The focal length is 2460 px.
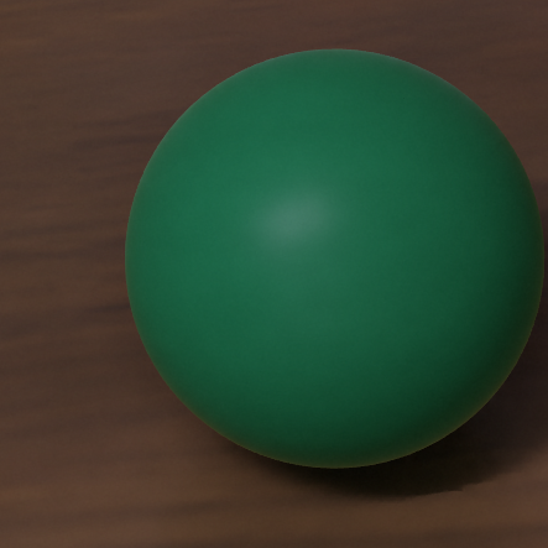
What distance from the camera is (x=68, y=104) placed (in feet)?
1.691

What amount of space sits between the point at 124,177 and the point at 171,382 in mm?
92

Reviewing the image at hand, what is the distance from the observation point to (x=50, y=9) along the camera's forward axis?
0.540 m

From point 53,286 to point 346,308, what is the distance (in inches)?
3.97

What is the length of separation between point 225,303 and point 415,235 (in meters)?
0.032

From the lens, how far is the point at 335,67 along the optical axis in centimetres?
40.7

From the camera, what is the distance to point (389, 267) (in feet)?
1.277

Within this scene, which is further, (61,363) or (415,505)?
(61,363)

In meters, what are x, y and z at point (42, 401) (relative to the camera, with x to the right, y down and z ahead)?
(-0.042, 0.023, 0.451)

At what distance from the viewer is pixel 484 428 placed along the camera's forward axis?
17.48 inches

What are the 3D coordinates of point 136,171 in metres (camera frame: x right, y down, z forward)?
(-0.028, -0.021, 0.499)

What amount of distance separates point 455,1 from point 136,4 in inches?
2.75

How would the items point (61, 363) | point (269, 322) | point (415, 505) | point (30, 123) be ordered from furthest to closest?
point (30, 123) → point (61, 363) → point (415, 505) → point (269, 322)

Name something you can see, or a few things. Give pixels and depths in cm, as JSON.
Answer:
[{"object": "green ball", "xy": [298, 269], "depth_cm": 38.9}]

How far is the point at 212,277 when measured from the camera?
15.54 inches

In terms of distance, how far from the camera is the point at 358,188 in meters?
0.390

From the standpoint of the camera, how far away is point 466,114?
1.339 ft

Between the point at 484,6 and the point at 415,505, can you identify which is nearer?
the point at 415,505
